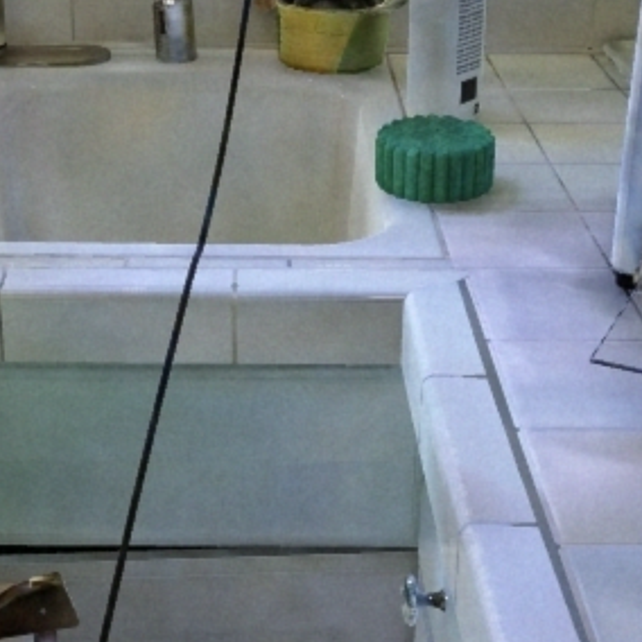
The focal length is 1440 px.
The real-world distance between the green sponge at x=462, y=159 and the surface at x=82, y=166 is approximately 48.8 centimetres.
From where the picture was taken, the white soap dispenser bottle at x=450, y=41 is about 124.5 centimetres away.
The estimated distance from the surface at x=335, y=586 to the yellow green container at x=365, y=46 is 57.8 centimetres.
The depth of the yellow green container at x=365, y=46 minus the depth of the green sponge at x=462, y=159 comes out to 30.8 centimetres.
